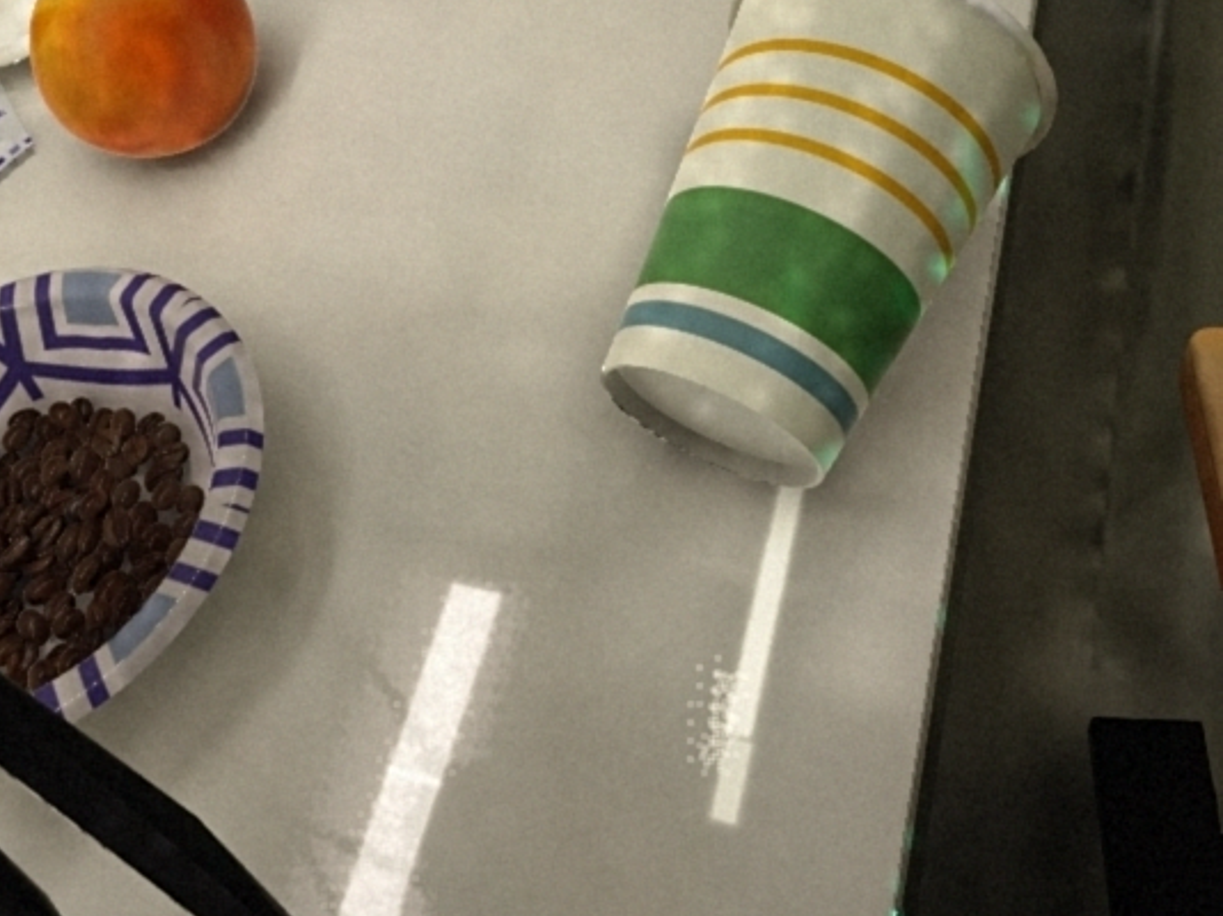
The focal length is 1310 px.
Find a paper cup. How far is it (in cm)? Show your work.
Position in the image: (788, 186)
Opposite edges: (694, 132), (936, 289)
Apparent size = √((936 − 694)² + (289 − 132)²) = 288 px
Actual size ≈ 7.0 cm
Depth = focal length × actual size ÷ apparent size = 1310 × 7.0 ÷ 288 = 31.8 cm
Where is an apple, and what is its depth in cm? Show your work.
Position in the image: (161, 37)
Opposite edges: (30, 50), (255, 50)
Apparent size = 255 − 30 = 225 px
Actual size ≈ 7.5 cm
Depth = focal length × actual size ÷ apparent size = 1310 × 7.5 ÷ 225 = 43.7 cm
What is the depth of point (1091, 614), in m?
1.15
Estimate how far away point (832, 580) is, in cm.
32.0
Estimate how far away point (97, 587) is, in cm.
36.6
